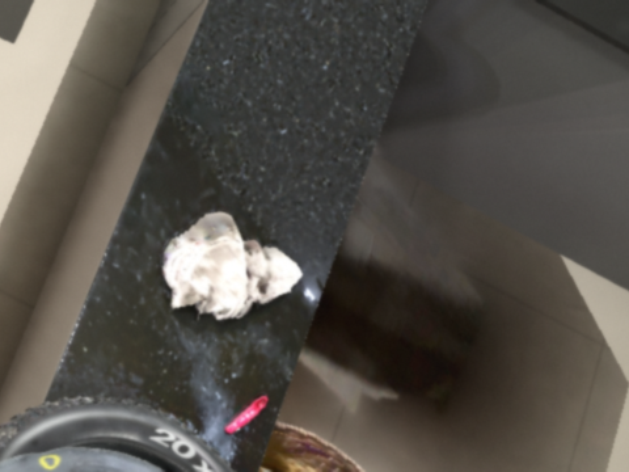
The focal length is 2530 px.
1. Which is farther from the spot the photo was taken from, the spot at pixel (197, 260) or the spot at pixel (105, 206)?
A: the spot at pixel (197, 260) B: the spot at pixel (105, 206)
B: the spot at pixel (105, 206)
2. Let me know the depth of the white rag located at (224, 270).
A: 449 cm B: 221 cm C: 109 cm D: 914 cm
A: 449 cm
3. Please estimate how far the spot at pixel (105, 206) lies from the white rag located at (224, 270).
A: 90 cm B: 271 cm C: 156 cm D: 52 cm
A: 90 cm
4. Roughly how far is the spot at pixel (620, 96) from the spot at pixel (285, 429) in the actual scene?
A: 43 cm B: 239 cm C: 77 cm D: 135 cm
D: 135 cm
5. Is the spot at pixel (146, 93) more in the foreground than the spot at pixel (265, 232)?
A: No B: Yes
A: No
